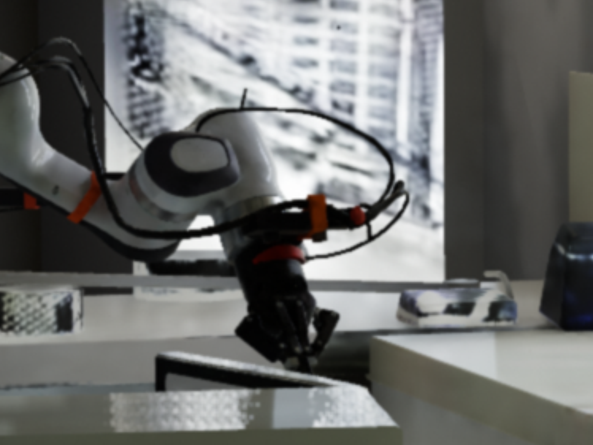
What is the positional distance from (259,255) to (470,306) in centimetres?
133.3

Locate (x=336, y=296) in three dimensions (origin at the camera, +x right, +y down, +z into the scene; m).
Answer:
(0.064, 0.117, 6.304)

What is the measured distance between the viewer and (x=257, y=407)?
4157mm

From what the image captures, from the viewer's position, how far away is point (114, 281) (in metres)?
5.75

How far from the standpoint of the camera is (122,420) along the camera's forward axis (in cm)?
406.3

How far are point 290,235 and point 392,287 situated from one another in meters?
1.47

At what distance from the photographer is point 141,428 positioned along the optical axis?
3994mm

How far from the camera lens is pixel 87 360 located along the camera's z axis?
18.668 ft

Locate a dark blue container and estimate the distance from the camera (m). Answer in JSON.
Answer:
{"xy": [570, 300], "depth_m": 5.812}

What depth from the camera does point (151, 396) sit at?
14.022 feet

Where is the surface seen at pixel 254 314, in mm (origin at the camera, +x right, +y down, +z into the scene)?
(-47, 103, 4512)

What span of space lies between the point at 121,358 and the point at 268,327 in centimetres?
120.1

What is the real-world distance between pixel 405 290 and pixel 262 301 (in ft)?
4.94

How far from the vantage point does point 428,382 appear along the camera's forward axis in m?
5.53

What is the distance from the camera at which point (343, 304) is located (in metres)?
6.18
